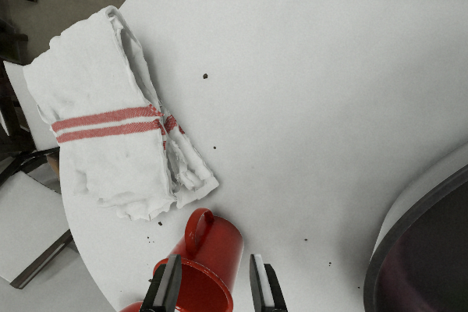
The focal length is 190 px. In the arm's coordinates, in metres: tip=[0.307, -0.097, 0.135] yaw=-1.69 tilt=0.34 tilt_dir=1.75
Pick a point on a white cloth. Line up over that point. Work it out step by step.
White cloth: pixel (115, 116)
Going straight down, the gripper lands at: (244, 190)
Gap right in the picture ≈ -0.130 m
Gap up in the picture ≈ 0.083 m
Picture right, in the arm's axes = (cos(yaw), sin(yaw)) = (cos(-1.69), sin(-1.69)) = (-0.119, -0.993)
Picture up, in the arm's axes = (-sin(yaw), cos(yaw)) = (0.993, -0.119)
Move = gap right × picture right + gap up × picture up = -0.130 × (-0.119, -0.993) + 0.083 × (0.993, -0.119) = (0.098, 0.119) m
Target = tip + move = (0.307, -0.097) + (0.098, 0.119) = (0.405, 0.022) m
Distance to move = √(0.098² + 0.119²) = 0.154 m
Lined up before the move (within 0.02 m)? 0.154 ≥ 0.02, so no
